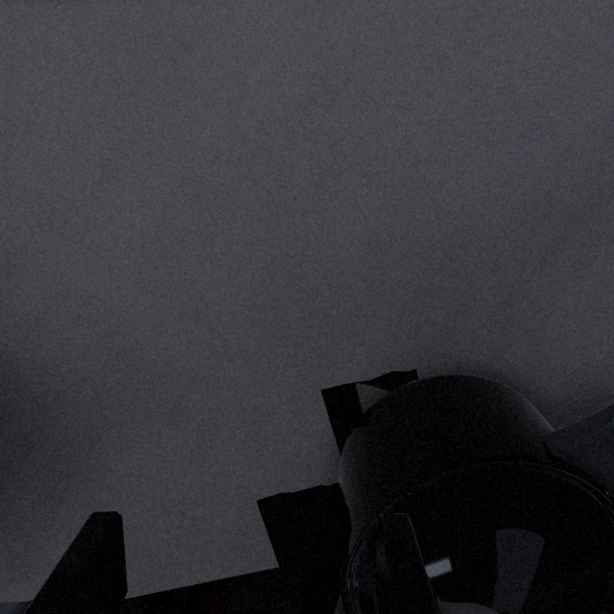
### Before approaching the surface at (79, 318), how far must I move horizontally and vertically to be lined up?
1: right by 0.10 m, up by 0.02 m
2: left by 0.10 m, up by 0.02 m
2: left by 0.10 m, up by 0.02 m

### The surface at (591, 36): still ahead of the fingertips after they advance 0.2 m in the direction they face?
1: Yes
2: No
2: No

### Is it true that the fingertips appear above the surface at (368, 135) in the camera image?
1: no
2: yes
1: no

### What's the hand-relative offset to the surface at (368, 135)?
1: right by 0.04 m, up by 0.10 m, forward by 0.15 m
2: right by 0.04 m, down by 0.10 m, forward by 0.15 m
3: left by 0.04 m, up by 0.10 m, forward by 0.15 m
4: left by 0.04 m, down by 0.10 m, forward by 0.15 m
1: right by 0.04 m, up by 0.10 m, forward by 0.15 m

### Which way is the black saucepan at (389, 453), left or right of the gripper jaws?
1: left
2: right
2: right

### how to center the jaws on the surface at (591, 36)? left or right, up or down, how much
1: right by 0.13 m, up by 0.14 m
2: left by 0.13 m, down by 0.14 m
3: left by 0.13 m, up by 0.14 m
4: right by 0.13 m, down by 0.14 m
1: right by 0.13 m, up by 0.14 m

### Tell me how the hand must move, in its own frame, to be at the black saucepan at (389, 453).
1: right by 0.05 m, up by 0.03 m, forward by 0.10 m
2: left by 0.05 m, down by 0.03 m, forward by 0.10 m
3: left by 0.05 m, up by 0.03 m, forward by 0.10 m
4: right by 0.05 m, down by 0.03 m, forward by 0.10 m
4: right by 0.05 m, down by 0.03 m, forward by 0.10 m

